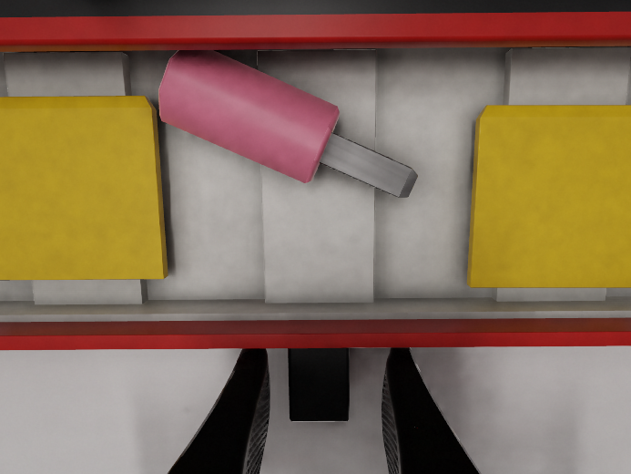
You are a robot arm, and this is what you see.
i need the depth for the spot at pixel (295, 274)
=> 12.4 cm
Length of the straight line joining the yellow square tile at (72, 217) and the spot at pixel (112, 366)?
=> 5.4 cm
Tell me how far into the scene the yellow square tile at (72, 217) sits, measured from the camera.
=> 11.9 cm
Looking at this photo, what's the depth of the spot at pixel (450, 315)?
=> 11.5 cm
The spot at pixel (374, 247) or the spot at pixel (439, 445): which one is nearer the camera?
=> The spot at pixel (439, 445)
